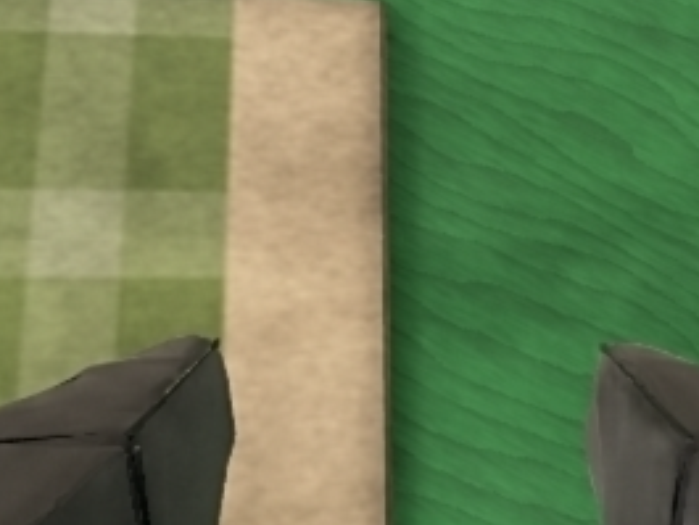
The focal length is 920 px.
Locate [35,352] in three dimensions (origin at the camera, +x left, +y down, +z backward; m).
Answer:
(0.045, 0.013, -0.137)

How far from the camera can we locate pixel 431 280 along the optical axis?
0.145 metres

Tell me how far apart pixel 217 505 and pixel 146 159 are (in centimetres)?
7.8

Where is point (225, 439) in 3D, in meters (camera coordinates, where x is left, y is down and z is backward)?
(0.011, 0.016, -0.083)

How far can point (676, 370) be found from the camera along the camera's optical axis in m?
0.070

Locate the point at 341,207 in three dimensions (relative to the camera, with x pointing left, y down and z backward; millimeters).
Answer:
(1, -9, -144)

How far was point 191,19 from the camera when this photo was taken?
15.1 centimetres

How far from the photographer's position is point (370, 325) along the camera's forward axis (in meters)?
0.139

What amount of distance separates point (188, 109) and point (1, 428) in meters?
0.095

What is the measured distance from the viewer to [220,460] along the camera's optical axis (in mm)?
81

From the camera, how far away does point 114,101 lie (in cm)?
14.7

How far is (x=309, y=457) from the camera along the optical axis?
0.440 ft

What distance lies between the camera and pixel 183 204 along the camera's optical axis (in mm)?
143

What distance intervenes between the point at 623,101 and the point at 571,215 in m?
0.022

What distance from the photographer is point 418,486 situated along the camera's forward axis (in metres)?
0.137
